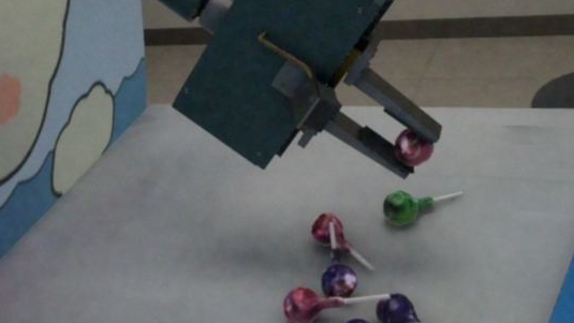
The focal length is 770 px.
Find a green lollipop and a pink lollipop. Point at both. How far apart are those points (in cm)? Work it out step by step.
Green lollipop: pixel (396, 213), depth ≈ 64.1 cm
Pink lollipop: pixel (406, 143), depth ≈ 52.8 cm
Offset across the image ≈ 6.0 cm
Depth offset = 64.1 - 52.8 = 11.3 cm
Total distance = √(offset across the image² + depth offset²) = √(6.0² + 11.3²) = 12.8 cm
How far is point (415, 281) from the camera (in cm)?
58.7
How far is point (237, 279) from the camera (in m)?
0.626
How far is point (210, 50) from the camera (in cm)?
53.1
